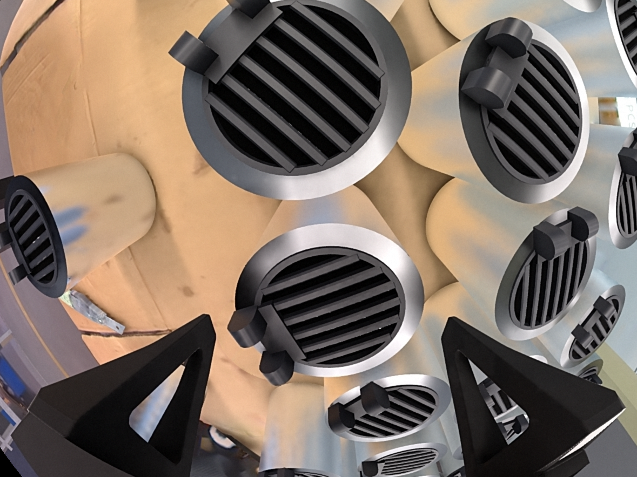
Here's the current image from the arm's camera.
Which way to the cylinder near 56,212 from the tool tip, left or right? The side of the gripper that the cylinder near 56,212 is on is the left.
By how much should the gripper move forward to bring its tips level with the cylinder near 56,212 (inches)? Depth-wise, along the approach, the cylinder near 56,212 lies in front of the fingers by 0.5 inches.
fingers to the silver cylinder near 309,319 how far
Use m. From the fingertips, the distance to the silver cylinder near 309,319 comes to 0.014 meters.
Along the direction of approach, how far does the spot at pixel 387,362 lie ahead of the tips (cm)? The forward offset of the spot at pixel 387,362 from the gripper's fingertips along the gripper's pointing direction is 1.8 centimeters.
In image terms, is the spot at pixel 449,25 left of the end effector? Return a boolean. false
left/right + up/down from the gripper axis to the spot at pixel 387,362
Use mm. The alignment correction needed for the spot at pixel 387,362 in the tool frame is 33 millimeters to the right and 47 millimeters down.
